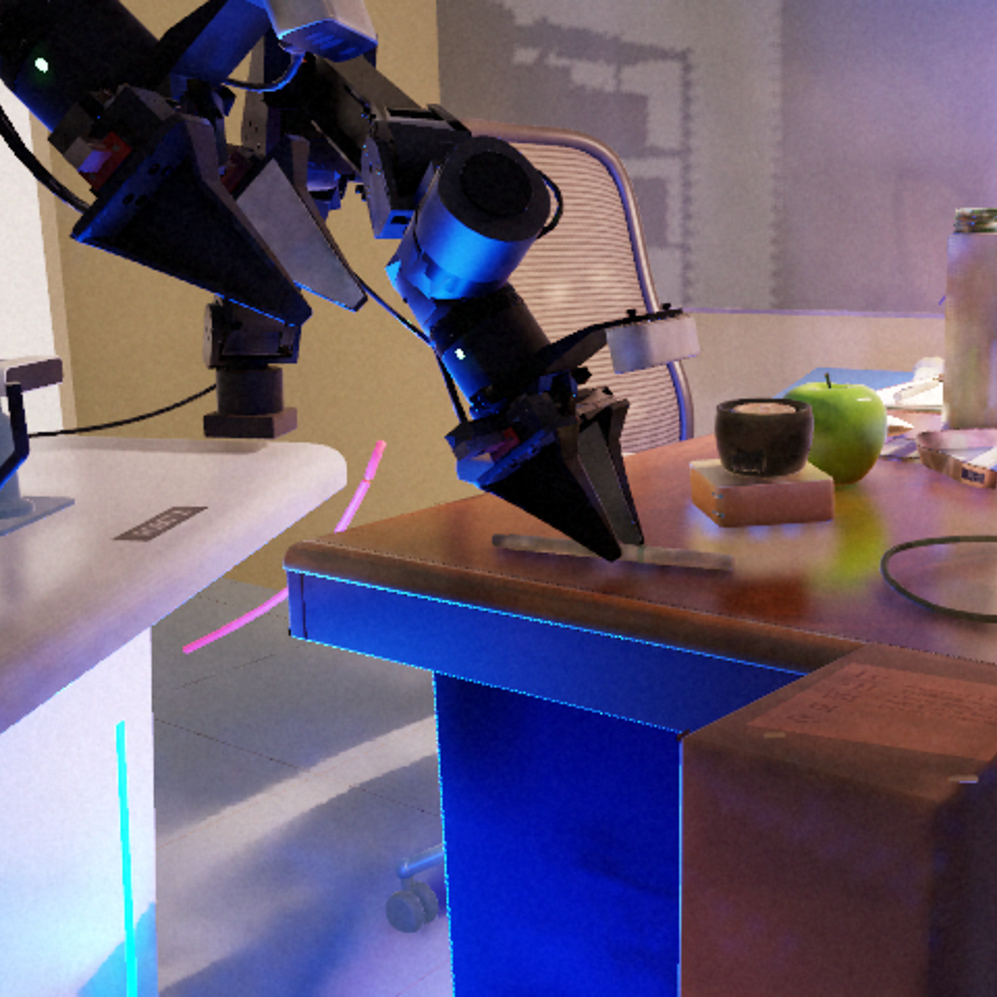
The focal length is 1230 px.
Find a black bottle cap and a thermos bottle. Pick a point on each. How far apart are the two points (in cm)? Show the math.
Black bottle cap: pixel (755, 437), depth ≈ 76.1 cm
Thermos bottle: pixel (973, 395), depth ≈ 99.7 cm
Difference in the image plane ≈ 20.4 cm
Depth difference = 99.7 - 76.1 = 23.6 cm
Straight-line distance = √(difference in the image plane² + depth difference²) = √(20.4² + 23.6²) = 31.2 cm
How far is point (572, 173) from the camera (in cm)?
183.6
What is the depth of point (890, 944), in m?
0.344
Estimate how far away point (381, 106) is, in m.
0.712
